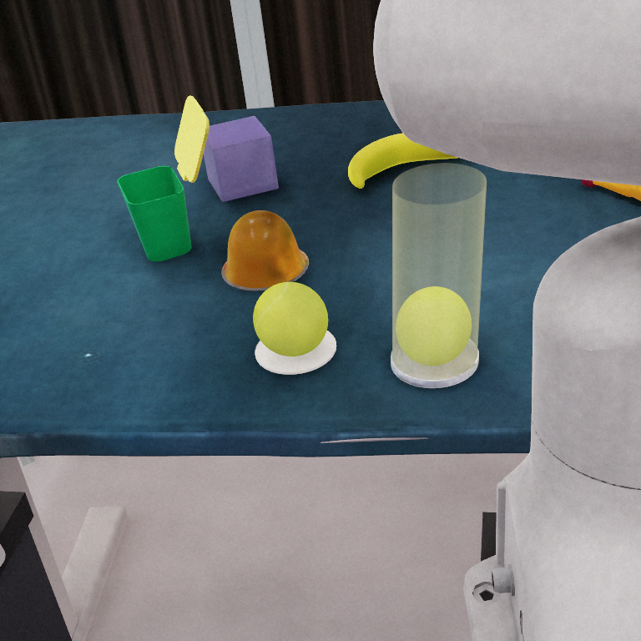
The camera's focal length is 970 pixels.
At what distance from the camera does the tennis ball at (302,315) appear? Roughly is fine. Reply in plain English. Looks like 32 inches.
Estimate the distance that separates the green box at (164,239) and the purple block at (251,165). Roughly is fine. Reply in plain English. Roughly 6 inches.
Estimate the camera's range to the green box at (164,239). Roughly is fine. Reply in plain English. 40 inches, roughly.
When you look at this picture and think about how far things are from the camera, which would you say is nearer, the orange snack cup at (265,241) or the purple block at (251,165)? Reply in plain English. Looks like the orange snack cup.
Which of these two is further from the camera: the transparent canister at (436,342), point (385,160)? Reply in plain English. Point (385,160) is further away.
